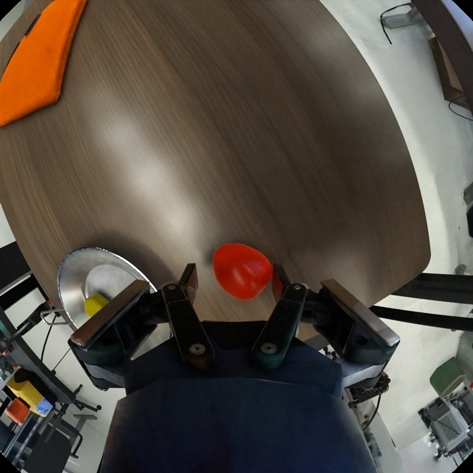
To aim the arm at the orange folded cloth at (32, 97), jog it 21.8 cm left and 18.3 cm up.
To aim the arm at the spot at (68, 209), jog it 17.0 cm left and 5.2 cm up.
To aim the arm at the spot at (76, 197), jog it 15.5 cm left and 6.4 cm up.
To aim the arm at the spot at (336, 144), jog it 8.2 cm right and 10.3 cm up.
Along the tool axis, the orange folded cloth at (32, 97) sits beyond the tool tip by 0.8 cm.
